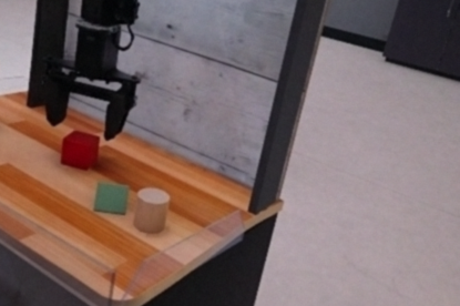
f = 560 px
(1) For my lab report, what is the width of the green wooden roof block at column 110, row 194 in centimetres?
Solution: 2.9 centimetres.
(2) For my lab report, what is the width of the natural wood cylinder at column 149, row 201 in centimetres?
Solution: 2.8 centimetres.
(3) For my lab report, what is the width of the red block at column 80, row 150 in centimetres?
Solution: 3.9 centimetres.
